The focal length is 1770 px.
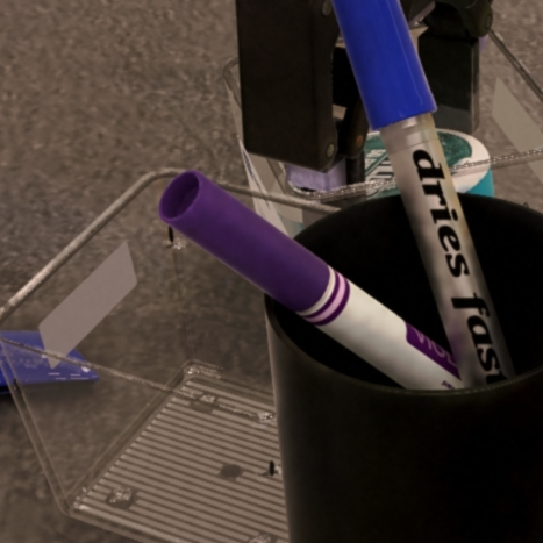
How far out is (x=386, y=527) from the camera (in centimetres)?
42.3

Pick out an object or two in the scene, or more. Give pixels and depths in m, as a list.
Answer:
- purple marker [393, 352]: 0.440 m
- blue-capped marker [420, 161]: 0.445 m

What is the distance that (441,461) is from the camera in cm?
40.6

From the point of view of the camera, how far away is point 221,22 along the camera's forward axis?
0.829 meters

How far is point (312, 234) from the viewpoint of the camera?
0.452m

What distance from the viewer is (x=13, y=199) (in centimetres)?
71.6

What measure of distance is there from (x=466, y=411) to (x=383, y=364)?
0.048 m

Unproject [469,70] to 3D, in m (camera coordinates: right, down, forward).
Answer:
(0.070, -0.072, 0.630)

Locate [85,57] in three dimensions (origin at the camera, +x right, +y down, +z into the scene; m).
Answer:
(-0.084, -0.097, 0.809)

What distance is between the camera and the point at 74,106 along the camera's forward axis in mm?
774

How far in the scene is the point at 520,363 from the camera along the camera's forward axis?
1.566 feet

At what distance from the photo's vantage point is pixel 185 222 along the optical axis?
1.307 feet
